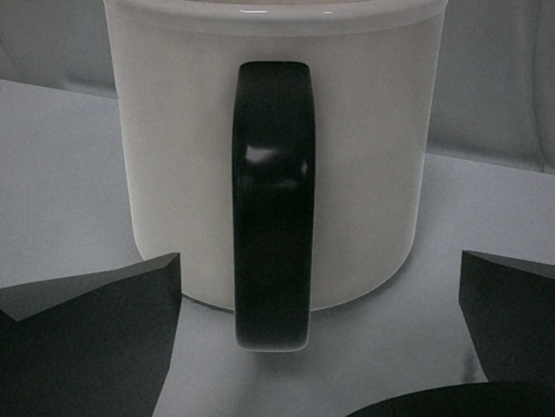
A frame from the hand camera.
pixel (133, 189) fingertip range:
0.081 m
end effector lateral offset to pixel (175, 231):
Left by 0.035 m
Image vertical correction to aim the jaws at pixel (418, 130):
Up
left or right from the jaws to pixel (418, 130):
Right
